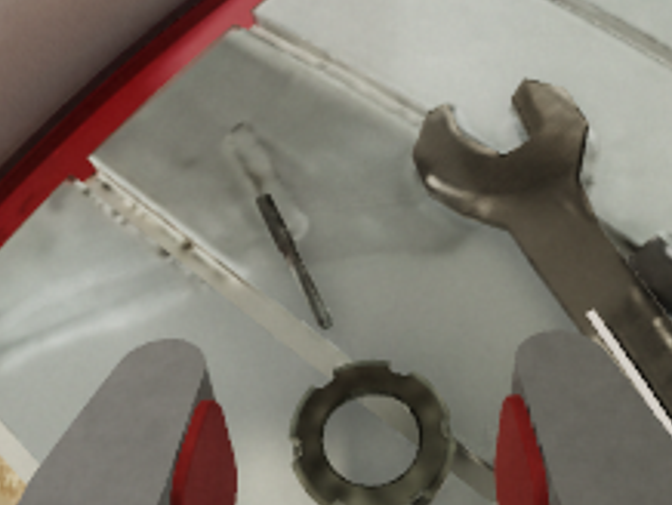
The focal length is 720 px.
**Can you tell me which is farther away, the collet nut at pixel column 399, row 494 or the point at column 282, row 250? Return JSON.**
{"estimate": "point at column 282, row 250"}

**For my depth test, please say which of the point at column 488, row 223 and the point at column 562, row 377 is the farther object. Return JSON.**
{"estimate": "point at column 488, row 223"}

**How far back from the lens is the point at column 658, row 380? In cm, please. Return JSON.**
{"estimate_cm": 19.2}

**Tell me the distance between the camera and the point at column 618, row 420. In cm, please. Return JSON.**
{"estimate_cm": 11.8}

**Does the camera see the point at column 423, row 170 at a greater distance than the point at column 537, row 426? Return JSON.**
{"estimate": true}

